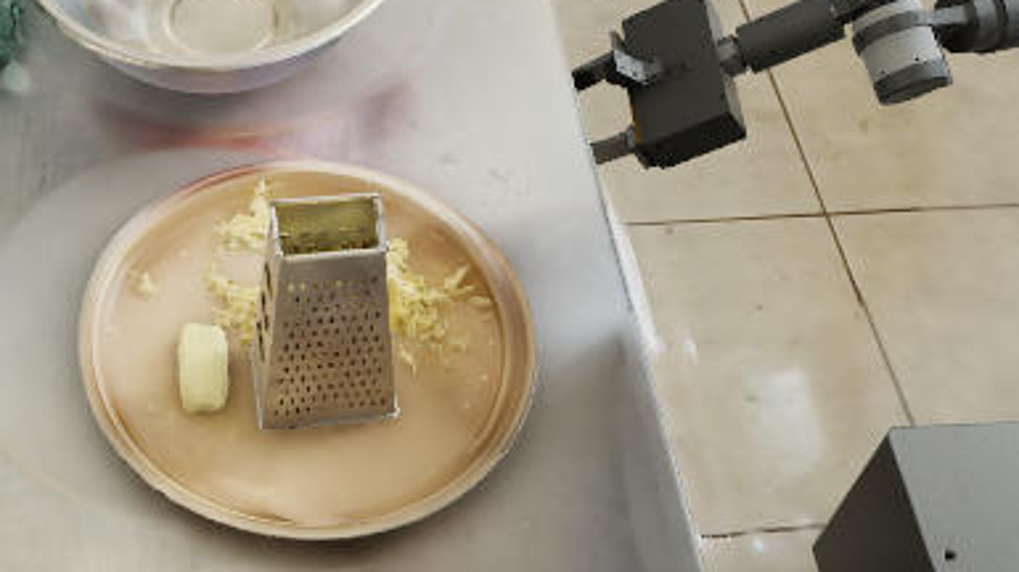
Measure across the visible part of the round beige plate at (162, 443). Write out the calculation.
Actual size ~ 28.2 cm
Opposite edges: (79, 350), (537, 350)
Size in the image = 537 - 79 = 458 px
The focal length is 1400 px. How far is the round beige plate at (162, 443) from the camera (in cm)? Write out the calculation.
Depth = focal length * actual size / size in the image = 1400 * 28.2 / 458 = 86.2 cm
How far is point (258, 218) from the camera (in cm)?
93.7
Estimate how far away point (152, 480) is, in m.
0.801
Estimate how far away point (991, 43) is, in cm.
123.6
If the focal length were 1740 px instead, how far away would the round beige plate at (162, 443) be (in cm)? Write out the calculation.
Depth = focal length * actual size / size in the image = 1740 * 28.2 / 458 = 107.1 cm
